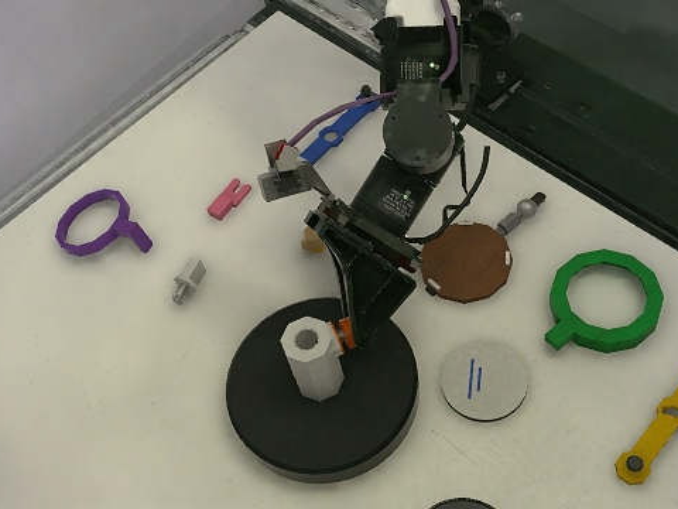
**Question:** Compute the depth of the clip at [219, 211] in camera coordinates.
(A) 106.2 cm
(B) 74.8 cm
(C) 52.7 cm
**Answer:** A

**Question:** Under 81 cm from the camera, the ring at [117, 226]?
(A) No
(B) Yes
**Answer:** A

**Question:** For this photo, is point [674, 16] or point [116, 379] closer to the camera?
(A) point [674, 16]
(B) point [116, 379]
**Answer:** B

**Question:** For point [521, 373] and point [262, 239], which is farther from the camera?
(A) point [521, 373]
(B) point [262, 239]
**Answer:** B

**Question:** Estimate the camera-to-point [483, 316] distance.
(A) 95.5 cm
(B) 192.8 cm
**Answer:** A

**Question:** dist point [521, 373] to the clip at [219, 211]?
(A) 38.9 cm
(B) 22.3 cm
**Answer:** A

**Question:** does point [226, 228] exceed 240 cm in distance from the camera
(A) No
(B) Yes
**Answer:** A

